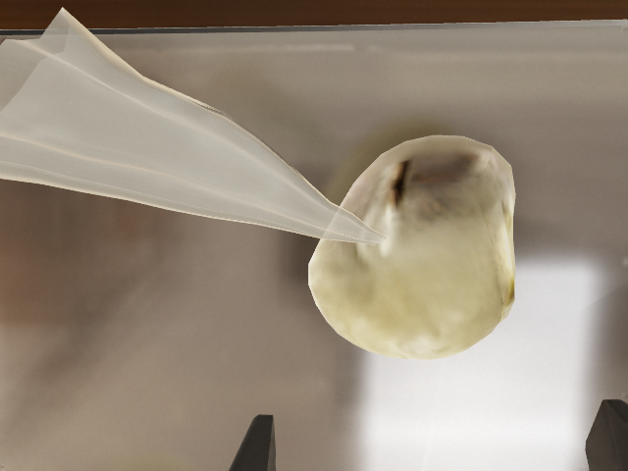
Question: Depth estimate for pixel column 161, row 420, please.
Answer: 21.9 cm

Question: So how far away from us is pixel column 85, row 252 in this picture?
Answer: 20.4 cm

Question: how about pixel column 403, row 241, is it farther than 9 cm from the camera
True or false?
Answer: true

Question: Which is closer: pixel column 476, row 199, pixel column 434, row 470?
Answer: pixel column 476, row 199

